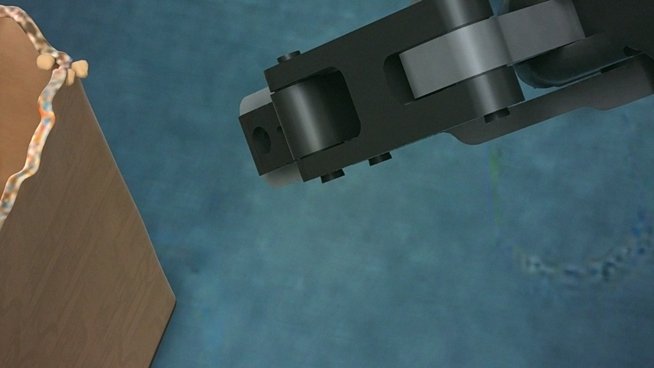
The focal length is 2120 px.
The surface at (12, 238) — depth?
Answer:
About 50.5 centimetres
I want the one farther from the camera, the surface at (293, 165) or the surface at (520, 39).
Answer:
The surface at (293, 165)
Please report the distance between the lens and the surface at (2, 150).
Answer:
About 59.0 centimetres
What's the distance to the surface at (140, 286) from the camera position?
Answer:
About 61.8 centimetres
